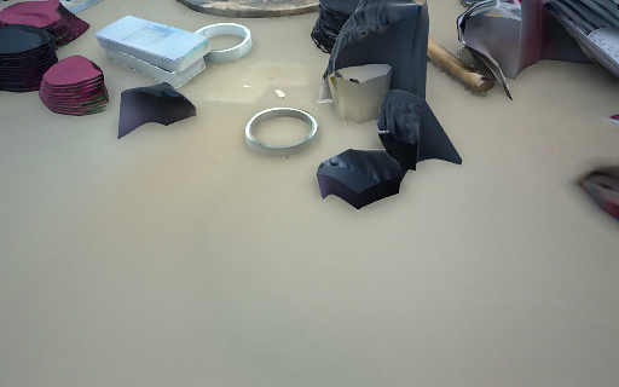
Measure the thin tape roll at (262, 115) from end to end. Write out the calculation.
Physical span: about 8.6 cm
Edge pixels: (245, 131), (316, 131)
Span in pixels = 316 - 245 = 71 px
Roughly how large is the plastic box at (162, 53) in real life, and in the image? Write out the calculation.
Physical span: about 17.1 cm
Edge pixels: (94, 33), (205, 66)
Span in pixels = sqrt((205 - 94)^2 + (66 - 33)^2) = 116 px
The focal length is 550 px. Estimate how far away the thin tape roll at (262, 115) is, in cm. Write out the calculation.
Distance = focal length * physical span / span in pixels = 550 * 8.6 / 71 = 66.6 cm
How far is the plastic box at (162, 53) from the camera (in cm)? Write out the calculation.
Distance = focal length * physical span / span in pixels = 550 * 17.1 / 116 = 81.1 cm
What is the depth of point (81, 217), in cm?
59.1
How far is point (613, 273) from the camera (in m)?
0.51
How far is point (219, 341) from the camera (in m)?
0.48
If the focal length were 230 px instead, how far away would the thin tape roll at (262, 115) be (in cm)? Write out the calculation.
Distance = focal length * physical span / span in pixels = 230 * 8.6 / 71 = 27.9 cm
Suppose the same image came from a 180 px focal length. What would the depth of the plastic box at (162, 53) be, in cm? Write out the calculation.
Distance = focal length * physical span / span in pixels = 180 * 17.1 / 116 = 26.5 cm
